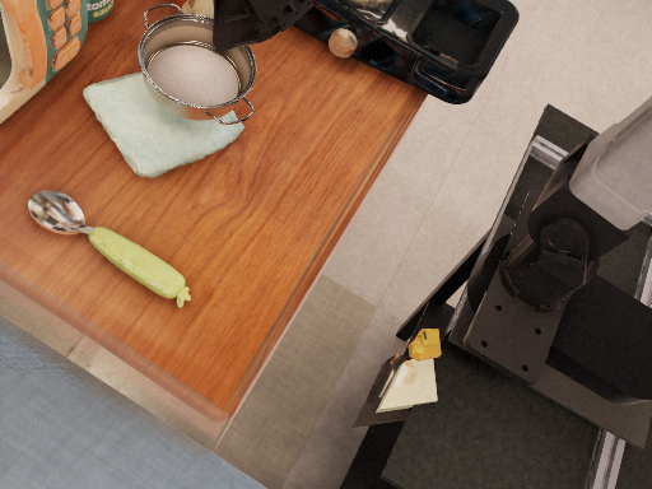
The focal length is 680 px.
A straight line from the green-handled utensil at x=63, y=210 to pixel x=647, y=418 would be 554 mm long.
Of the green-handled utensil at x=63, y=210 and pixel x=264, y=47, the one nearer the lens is the green-handled utensil at x=63, y=210.
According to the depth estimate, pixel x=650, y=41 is 2078 mm from the camera.
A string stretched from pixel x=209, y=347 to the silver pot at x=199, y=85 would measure 228 mm.
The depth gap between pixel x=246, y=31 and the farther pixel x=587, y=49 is 1404 mm.
